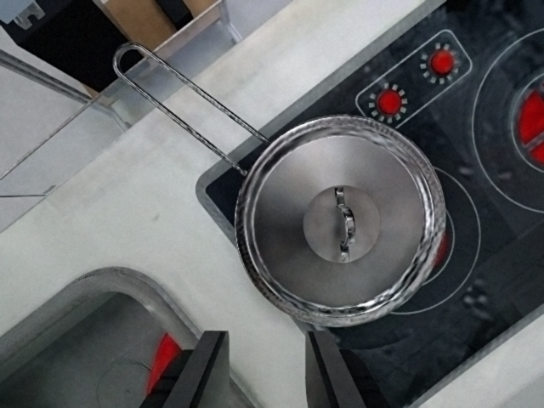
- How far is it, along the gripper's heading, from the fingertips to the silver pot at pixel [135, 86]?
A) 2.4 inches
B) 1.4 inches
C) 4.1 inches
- B) 1.4 inches
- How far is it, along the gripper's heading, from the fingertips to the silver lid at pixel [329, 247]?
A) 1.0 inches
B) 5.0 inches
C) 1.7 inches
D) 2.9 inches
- C) 1.7 inches
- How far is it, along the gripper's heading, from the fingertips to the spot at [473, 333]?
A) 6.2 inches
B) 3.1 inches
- B) 3.1 inches
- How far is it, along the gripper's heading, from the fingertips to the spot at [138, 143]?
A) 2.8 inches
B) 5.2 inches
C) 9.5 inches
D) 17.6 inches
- A) 2.8 inches
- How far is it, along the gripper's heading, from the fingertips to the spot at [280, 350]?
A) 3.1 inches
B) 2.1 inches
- A) 3.1 inches
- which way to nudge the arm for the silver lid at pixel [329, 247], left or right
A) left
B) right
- B) right
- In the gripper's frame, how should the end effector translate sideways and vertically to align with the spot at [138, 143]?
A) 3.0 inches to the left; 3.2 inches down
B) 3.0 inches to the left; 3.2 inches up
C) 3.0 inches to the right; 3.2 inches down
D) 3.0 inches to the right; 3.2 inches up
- B) 3.0 inches to the left; 3.2 inches up
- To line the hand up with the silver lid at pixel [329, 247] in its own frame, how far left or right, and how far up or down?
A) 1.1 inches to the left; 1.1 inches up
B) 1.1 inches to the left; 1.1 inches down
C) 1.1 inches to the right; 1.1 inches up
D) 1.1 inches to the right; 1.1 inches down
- C) 1.1 inches to the right; 1.1 inches up
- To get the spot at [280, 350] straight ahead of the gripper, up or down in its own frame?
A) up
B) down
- B) down
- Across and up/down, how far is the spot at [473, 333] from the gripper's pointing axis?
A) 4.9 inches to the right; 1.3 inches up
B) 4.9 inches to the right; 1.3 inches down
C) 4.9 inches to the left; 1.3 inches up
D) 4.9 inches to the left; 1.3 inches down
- B) 4.9 inches to the right; 1.3 inches down
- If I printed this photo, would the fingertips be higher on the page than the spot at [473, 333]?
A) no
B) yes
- A) no
